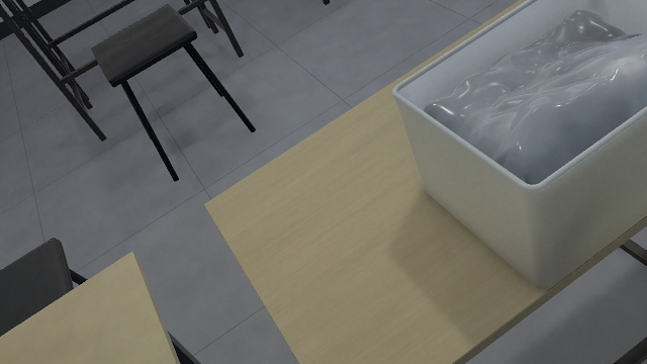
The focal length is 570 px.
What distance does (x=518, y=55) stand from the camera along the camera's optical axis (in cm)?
61.5

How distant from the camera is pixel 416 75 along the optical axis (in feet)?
1.98

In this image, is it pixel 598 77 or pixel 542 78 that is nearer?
pixel 598 77

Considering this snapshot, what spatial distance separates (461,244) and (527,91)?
178 mm

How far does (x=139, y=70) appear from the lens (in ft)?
6.06

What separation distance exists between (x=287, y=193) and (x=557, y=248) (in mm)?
366

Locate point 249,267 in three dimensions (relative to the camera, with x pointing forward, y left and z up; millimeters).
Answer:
(706, 92, -105)

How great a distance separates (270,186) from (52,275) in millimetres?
735

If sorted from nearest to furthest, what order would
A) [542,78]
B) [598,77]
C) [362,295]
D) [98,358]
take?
[598,77]
[542,78]
[362,295]
[98,358]

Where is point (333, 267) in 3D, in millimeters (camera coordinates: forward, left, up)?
(664, -11, -99)

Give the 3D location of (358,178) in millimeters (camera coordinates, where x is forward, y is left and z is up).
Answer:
(749, -46, 5)

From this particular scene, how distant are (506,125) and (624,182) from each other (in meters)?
0.12

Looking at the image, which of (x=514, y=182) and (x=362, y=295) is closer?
(x=514, y=182)

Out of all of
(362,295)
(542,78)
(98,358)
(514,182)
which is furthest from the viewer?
(98,358)

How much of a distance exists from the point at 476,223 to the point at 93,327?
1.598ft

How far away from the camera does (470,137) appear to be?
554mm

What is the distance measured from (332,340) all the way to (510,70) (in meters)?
0.34

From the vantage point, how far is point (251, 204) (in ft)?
2.56

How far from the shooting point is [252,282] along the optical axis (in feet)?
2.26

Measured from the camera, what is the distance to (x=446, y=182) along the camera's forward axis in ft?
2.01

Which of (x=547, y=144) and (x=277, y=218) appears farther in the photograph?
(x=277, y=218)

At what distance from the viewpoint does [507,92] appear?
0.57 m

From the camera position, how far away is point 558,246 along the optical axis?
52.1cm
